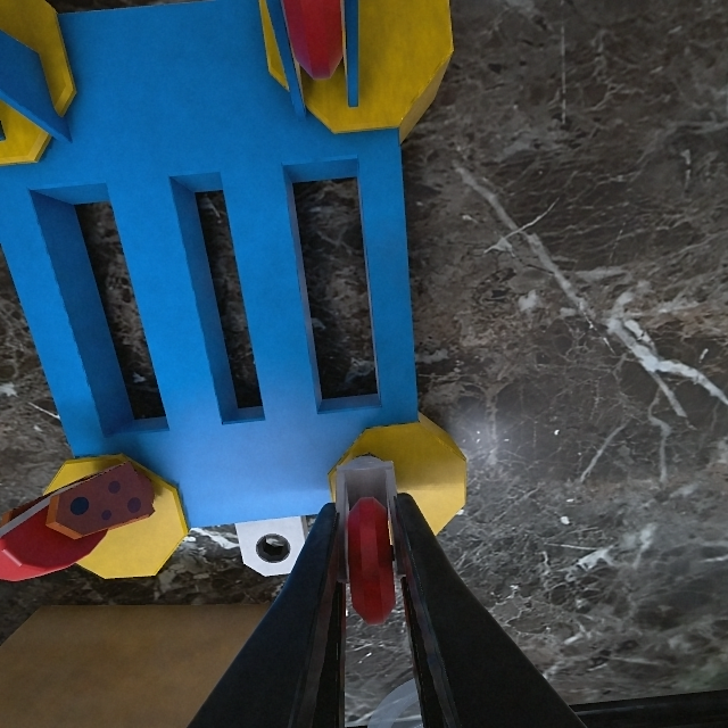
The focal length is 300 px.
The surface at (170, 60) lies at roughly nine centimetres from the camera.
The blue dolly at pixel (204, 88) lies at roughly nine centimetres from the camera.
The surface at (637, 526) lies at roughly fifteen centimetres from the camera.
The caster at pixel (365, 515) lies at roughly eight centimetres from the camera.
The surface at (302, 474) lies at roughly twelve centimetres from the camera.
